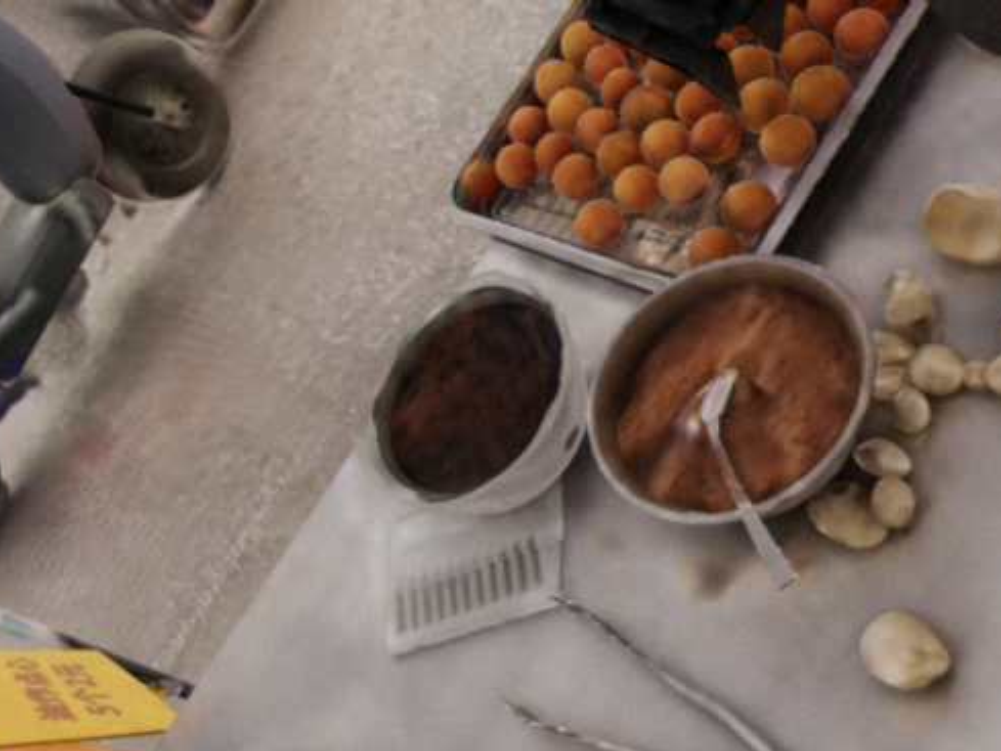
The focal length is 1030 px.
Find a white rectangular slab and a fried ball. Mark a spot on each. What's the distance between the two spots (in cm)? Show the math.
White rectangular slab: at (492, 580), depth ≈ 75.9 cm
Fried ball: at (725, 140), depth ≈ 76.3 cm
Offset in the image plane ≈ 36.7 cm
Depth offset = 76.3 − 75.9 = 0.4 cm
Straight-line distance = √(offset in the image plane² + depth offset²) = √(36.7² + 0.4²) = 36.7 cm
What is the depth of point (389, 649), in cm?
78.6
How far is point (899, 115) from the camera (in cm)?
73.7
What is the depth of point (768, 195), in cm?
71.7
